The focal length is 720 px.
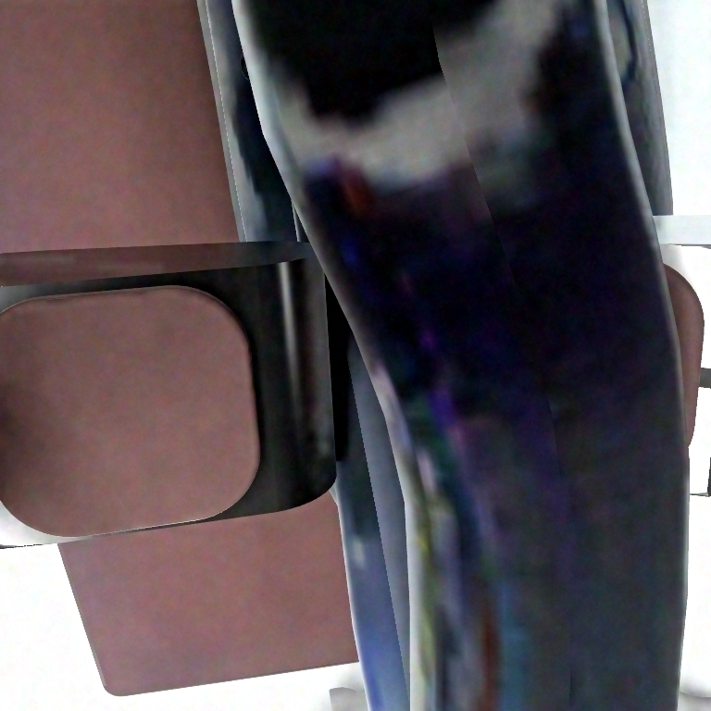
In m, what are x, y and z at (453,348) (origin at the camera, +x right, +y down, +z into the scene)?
(0.009, -0.001, 0.064)

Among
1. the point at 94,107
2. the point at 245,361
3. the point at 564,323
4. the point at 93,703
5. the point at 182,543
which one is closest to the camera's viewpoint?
the point at 564,323

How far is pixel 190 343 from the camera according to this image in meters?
0.084

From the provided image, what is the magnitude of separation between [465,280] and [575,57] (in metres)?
0.020

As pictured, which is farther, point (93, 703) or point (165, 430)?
point (93, 703)

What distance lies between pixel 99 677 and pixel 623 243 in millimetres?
243

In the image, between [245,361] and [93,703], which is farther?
[93,703]

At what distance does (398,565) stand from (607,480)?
48mm

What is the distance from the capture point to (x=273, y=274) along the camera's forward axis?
0.087 meters

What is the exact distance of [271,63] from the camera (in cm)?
6.3

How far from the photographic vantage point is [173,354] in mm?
84

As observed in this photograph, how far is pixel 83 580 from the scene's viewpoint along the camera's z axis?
227mm

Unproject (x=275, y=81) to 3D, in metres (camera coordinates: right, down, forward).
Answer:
(-0.007, -0.024, 0.063)

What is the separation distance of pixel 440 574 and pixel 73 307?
49 mm

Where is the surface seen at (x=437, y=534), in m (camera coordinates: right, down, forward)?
(0.008, 0.018, 0.072)

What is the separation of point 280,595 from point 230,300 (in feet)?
0.554

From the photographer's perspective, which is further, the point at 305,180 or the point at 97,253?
the point at 97,253

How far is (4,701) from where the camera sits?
0.806 feet

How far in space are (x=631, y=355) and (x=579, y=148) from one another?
0.019 metres

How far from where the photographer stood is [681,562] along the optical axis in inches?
2.84

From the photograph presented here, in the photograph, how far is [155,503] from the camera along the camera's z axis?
8.9 centimetres

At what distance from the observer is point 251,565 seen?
22.9cm

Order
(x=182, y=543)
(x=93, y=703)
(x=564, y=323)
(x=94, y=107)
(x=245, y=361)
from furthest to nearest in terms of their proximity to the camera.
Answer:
1. (x=93, y=703)
2. (x=182, y=543)
3. (x=94, y=107)
4. (x=245, y=361)
5. (x=564, y=323)
